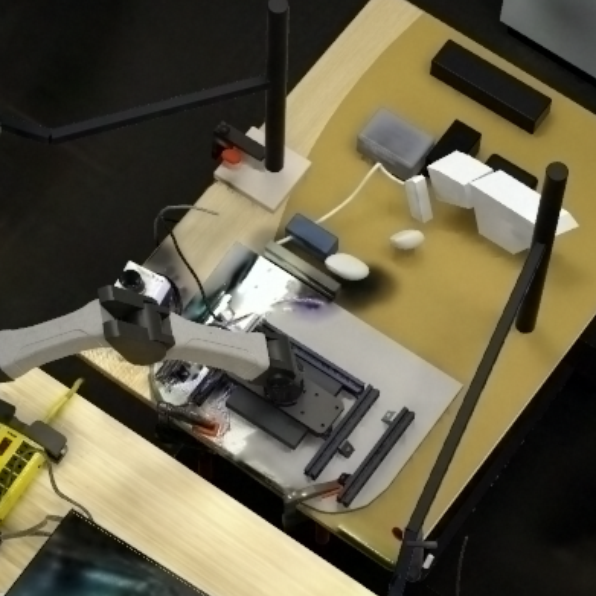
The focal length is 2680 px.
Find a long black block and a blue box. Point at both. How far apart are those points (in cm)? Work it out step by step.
Long black block: pixel (519, 104), depth ~ 469.7 cm
Blue box: pixel (320, 240), depth ~ 456.5 cm
Gap across the image ~ 42.5 cm
Depth gap = 469.7 - 456.5 = 13.2 cm
Distance = sqrt(gap across the image**2 + depth gap**2) = sqrt(42.5**2 + 13.2**2) = 44.5 cm
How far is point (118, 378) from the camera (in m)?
4.485
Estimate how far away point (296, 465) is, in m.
4.401
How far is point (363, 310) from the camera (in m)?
4.552
